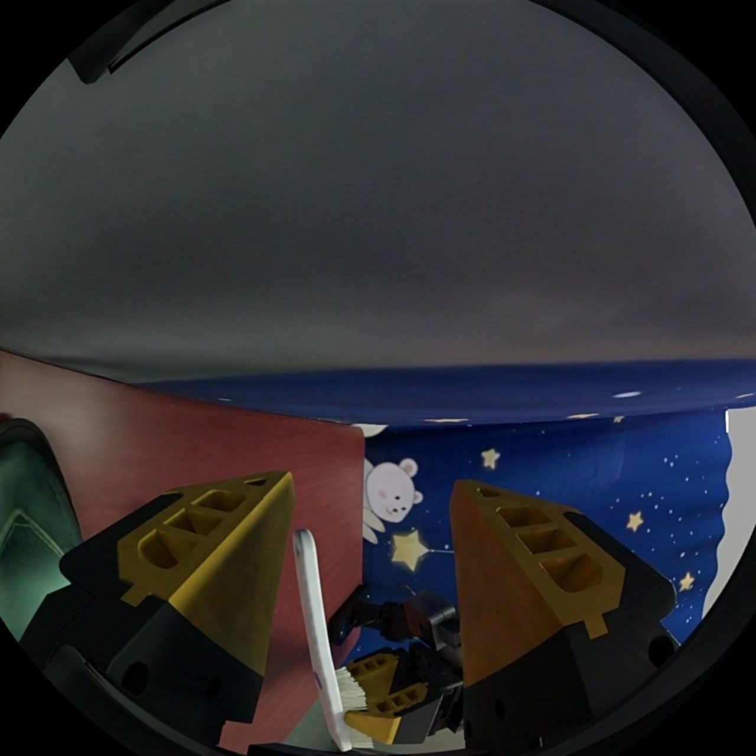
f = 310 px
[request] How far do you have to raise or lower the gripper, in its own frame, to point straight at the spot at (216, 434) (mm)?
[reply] 98 mm down.
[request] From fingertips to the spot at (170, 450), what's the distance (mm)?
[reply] 217 mm.
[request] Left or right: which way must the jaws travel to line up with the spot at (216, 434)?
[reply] Left.
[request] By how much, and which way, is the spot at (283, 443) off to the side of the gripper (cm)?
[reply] 13.0 cm to the left.
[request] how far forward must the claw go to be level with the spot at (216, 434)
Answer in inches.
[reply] 6.0 in.
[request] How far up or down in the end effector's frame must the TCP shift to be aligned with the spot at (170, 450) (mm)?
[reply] 78 mm down.
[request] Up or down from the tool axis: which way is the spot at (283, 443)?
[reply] Down.
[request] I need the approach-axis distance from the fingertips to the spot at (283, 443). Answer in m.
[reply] 0.246 m.
